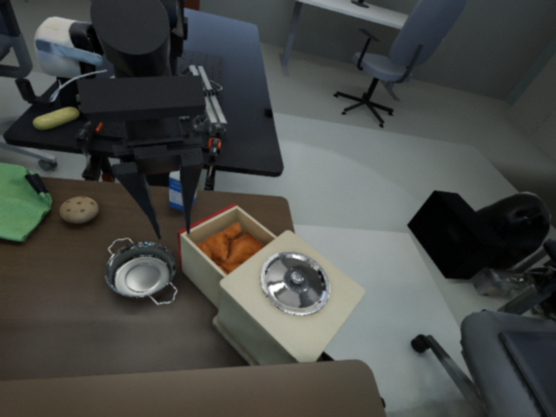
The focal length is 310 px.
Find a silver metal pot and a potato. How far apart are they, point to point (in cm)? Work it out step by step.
Silver metal pot: pixel (154, 273), depth: about 49.5 cm
Potato: pixel (81, 205), depth: about 52.2 cm
Gap in the image plane: about 17.5 cm
Depth gap = 52.2 - 49.5 = 2.7 cm
Total distance = sqrt(gap in the image plane^2 + depth gap^2) = sqrt(17.5^2 + 2.7^2) = 17.7 cm
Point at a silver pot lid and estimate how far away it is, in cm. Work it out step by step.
Pixel: (292, 280)
Opposite edges: (269, 258), (320, 309)
Size in the image = sqrt((320 - 269)^2 + (309 - 258)^2) = 72 px
Real size: about 9.7 cm
Depth = focal length * real size / size in the image = 310 * 9.7 / 72 = 41.8 cm
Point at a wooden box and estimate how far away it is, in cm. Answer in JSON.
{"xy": [240, 307], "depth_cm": 37.7}
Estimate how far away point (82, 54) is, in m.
0.646
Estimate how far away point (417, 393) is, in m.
1.173
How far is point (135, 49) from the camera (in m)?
0.242
